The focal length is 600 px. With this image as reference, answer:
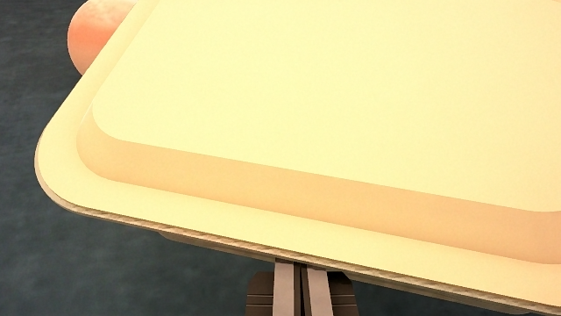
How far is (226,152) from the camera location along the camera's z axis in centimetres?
16.8

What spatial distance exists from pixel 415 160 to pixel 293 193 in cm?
3.4

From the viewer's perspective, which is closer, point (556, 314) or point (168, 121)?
point (556, 314)

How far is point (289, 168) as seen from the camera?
0.162 m

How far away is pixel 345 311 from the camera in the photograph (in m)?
0.148

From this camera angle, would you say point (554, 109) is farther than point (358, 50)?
No

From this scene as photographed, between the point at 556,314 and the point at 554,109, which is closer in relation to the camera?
the point at 556,314

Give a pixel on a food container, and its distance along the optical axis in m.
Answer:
[512,306], 0.143 m

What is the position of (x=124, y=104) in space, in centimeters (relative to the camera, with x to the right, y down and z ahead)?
(-4.8, -1.7, 18.6)

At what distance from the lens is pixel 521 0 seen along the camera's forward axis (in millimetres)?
198

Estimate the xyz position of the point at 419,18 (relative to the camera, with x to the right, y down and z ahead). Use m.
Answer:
(0.046, -0.046, 0.197)

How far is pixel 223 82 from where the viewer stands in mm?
187

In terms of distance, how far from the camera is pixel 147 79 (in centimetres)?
19.2

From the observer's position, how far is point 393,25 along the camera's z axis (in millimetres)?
196

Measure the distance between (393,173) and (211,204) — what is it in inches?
2.04

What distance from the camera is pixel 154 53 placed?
0.658 ft

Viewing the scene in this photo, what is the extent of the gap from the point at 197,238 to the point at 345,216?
4.1 cm
